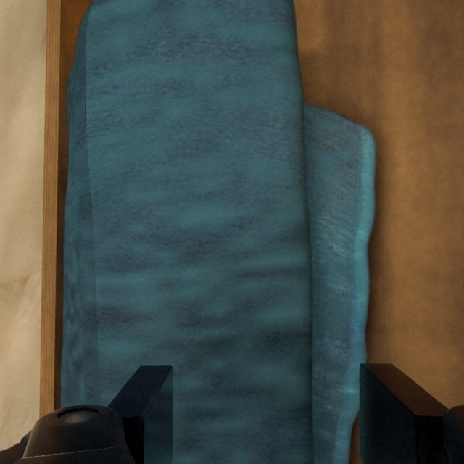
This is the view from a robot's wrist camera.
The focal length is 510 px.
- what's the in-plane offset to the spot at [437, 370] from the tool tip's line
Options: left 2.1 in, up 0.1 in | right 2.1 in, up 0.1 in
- right 2.1 in, up 0.1 in
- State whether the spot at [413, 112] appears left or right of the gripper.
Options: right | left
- right
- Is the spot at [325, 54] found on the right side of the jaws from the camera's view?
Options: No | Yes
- Yes
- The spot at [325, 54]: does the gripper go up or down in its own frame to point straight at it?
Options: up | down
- up
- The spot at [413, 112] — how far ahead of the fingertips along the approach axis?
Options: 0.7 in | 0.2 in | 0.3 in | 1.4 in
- 1.4 in
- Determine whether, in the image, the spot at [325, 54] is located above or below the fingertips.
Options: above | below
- above
